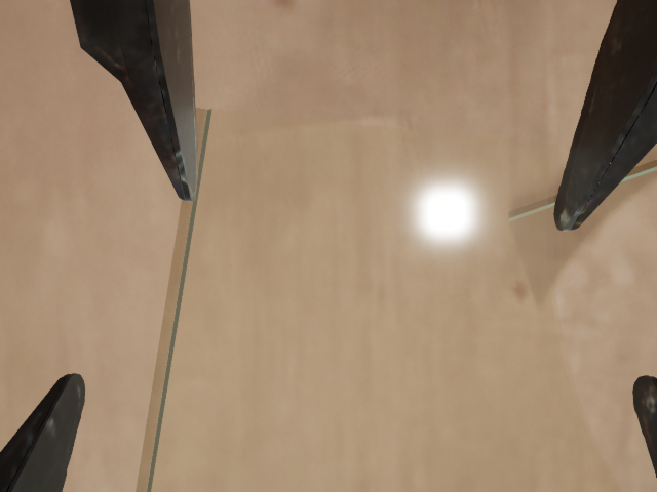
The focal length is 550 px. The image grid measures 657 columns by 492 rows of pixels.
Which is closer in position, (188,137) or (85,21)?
(85,21)

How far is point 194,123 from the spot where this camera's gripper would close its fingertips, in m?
0.05

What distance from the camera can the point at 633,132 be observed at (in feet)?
0.30

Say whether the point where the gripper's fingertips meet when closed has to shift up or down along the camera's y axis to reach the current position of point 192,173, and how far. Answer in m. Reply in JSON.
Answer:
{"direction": "up", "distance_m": 0.031}

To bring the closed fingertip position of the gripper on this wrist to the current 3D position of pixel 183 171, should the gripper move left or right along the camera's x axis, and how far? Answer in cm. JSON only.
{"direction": "left", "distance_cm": 3.3}

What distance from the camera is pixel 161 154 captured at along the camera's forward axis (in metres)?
0.10

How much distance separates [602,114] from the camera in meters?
0.10

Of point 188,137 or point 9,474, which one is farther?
point 188,137

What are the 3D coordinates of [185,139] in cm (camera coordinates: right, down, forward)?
(-2.7, -2.0, 10.4)

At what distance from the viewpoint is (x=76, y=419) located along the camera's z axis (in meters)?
0.10

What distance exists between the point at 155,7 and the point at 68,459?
0.08 m

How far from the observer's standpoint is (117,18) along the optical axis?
0.08 metres

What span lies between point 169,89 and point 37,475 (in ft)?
0.21

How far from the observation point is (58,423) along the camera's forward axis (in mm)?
92

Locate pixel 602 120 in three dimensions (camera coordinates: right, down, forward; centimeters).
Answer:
(4.9, -2.3, 9.9)

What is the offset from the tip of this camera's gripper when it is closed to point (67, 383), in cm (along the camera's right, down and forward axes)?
(-5.1, 0.7, -1.3)

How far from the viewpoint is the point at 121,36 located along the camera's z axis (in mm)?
84

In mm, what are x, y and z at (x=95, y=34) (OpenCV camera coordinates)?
(-35, -32, 84)

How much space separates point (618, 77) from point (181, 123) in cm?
7.7

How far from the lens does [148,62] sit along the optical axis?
0.09 meters

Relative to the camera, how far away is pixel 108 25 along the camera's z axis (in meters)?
0.08

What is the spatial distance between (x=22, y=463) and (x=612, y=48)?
11.7 cm
